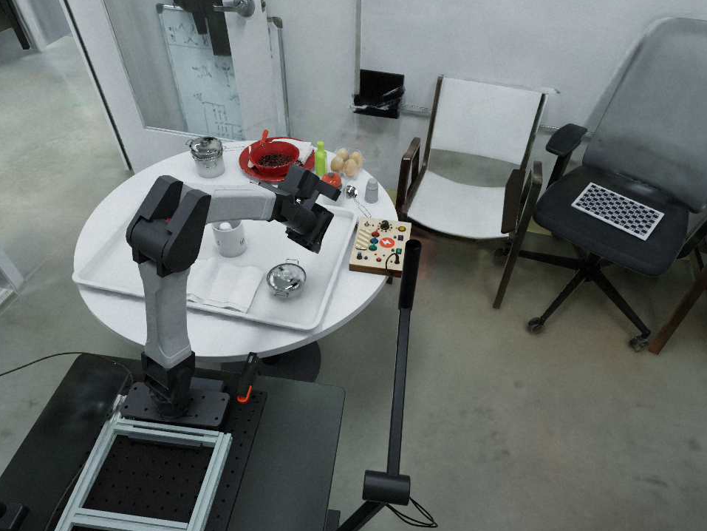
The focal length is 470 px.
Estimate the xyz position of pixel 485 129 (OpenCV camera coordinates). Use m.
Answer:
(0.576, -0.596, 2.054)

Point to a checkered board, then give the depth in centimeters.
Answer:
(639,222), 175.2 centimeters

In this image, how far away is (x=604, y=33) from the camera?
176.6 centimetres

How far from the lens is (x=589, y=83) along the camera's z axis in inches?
74.87

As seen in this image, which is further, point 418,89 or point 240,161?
point 418,89

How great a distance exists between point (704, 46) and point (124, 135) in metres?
2.642

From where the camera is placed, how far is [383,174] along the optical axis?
249.2 cm

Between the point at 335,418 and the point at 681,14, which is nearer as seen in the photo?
the point at 335,418

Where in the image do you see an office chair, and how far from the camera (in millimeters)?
(682, 128), 1731 millimeters

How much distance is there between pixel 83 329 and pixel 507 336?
71.23 inches

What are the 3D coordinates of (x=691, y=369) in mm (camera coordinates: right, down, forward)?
(1384, 426, 1908)

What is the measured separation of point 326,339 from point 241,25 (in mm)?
1363

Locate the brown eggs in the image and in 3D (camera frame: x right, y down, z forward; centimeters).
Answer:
[351,163], at (-0.7, -32.1, 148.7)

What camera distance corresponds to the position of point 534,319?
200.4 centimetres

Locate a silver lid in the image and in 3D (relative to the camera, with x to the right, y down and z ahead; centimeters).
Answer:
(285, 275), at (-16.8, 2.5, 116.5)

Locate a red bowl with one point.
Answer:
[273,147]

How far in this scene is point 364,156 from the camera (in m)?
2.443

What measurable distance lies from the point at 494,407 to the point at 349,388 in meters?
0.560

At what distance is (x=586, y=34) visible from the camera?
1.783 metres

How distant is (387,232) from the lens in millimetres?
1321

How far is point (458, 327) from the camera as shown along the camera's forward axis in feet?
6.697

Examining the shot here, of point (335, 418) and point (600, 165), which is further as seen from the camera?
point (600, 165)
